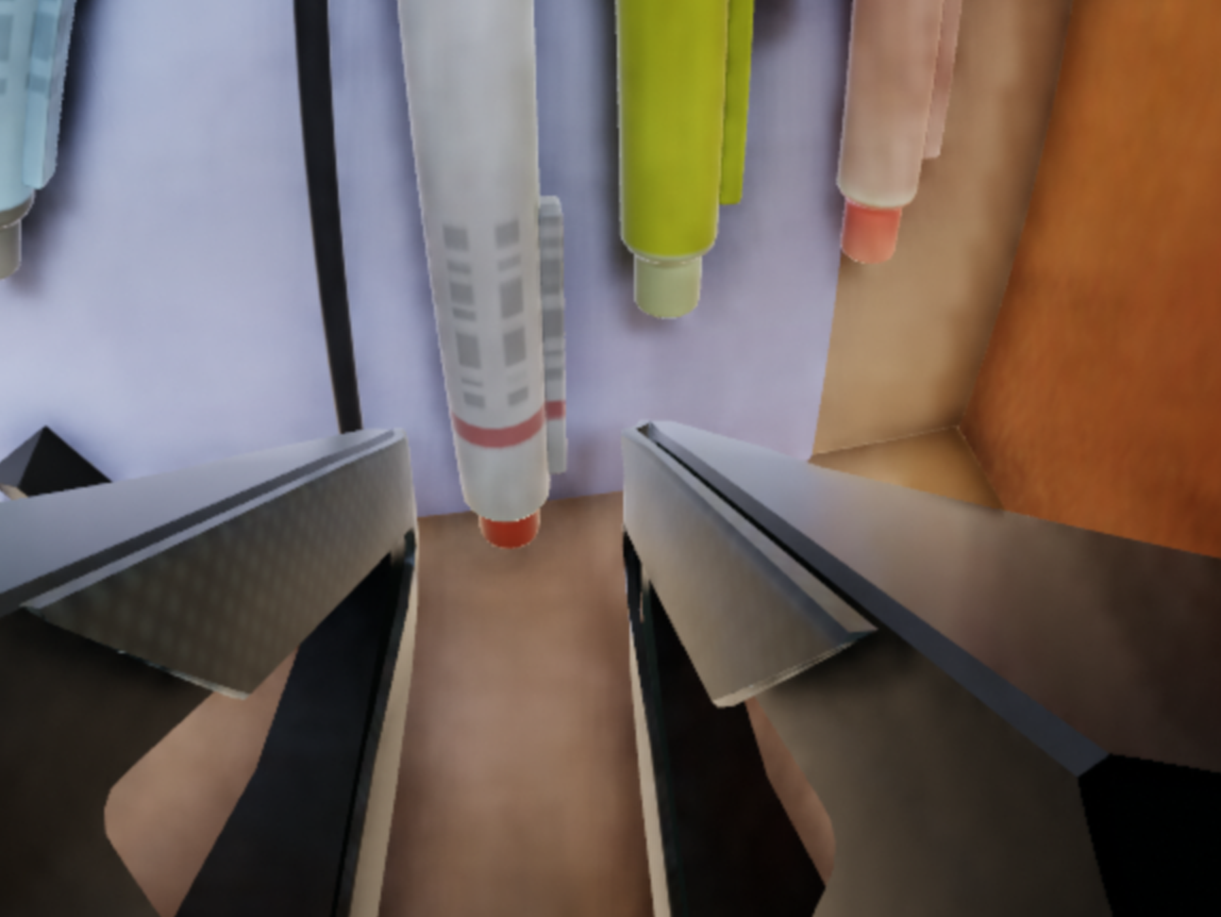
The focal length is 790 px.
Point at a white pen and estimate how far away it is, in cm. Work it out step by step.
Location: (511, 328)
Edge pixels: (412, 141), (537, 132)
Size in the image = √((537 - 412)² + (141 - 132)²) = 125 px
Actual size ≈ 1.1 cm
Depth = focal length · actual size / size in the image = 790 · 1.1 / 125 = 7.0 cm
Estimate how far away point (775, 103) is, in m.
0.075
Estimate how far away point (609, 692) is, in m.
0.089
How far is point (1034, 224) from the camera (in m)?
0.089
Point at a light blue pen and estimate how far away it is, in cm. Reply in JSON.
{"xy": [9, 58], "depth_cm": 5.3}
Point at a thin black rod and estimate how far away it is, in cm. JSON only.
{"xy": [339, 343], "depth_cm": 8.3}
